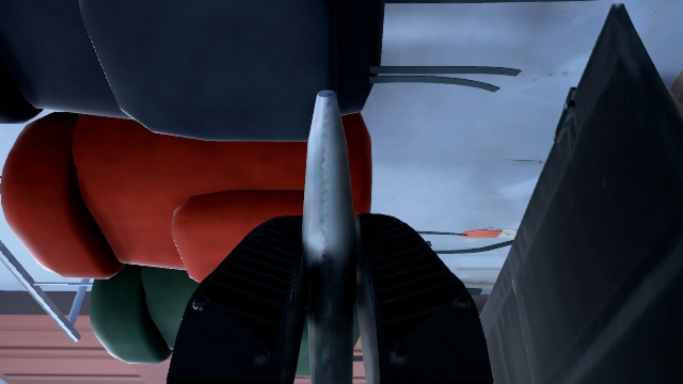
Q: What's the z-distance of pixel x=187, y=246 from the camera? (in mm) Just the number.
A: 784
Q: How far does the camera sit from pixel x=533, y=239? (in mm) Just the number.
A: 495
Q: What depth does the camera see pixel x=299, y=260 at? (in mm) Just the number.
A: 136
Q: Judging by depth only, is pixel x=377, y=233 nearer to the viewer than pixel x=625, y=320? True or false?
A: true
Q: does the camera sit more than 400 millimeters from pixel x=60, y=236
True or false?
A: true
Q: What's the distance from my viewpoint to pixel x=573, y=208? (in mm) Just the number.
A: 408
Q: How much distance lies between pixel x=573, y=208 and pixel x=299, y=260, point to point? (in mm) Just the number.
A: 328
